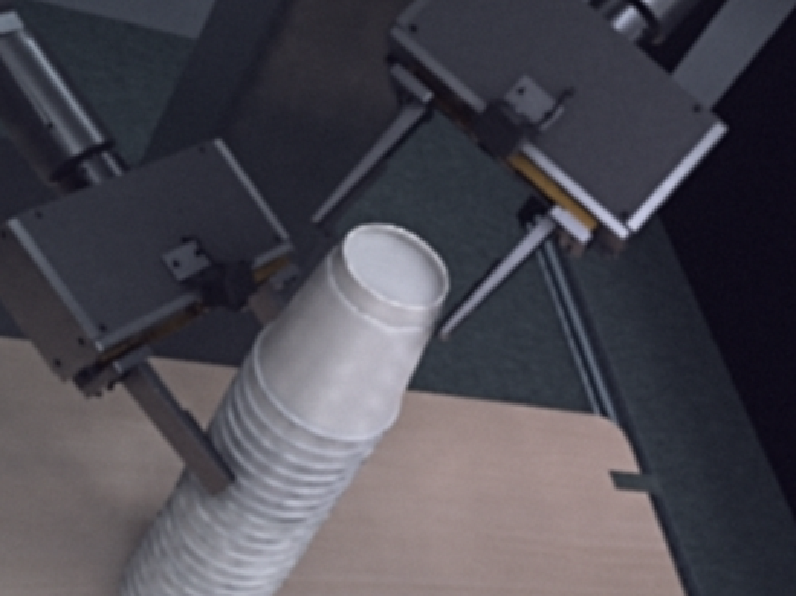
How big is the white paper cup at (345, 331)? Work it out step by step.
Real size ≈ 11.7 cm
Opposite edges: (304, 430), (390, 226)
Apparent size = √((390 − 304)² + (430 − 226)²) = 221 px
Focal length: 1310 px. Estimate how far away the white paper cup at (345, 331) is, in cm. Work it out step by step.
Depth = focal length × real size / apparent size = 1310 × 11.7 / 221 = 69.4 cm
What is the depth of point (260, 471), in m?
0.722
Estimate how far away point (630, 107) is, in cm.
67.8
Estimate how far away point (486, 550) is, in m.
1.033
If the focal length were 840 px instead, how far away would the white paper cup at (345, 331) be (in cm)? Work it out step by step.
Depth = focal length × real size / apparent size = 840 × 11.7 / 221 = 44.5 cm
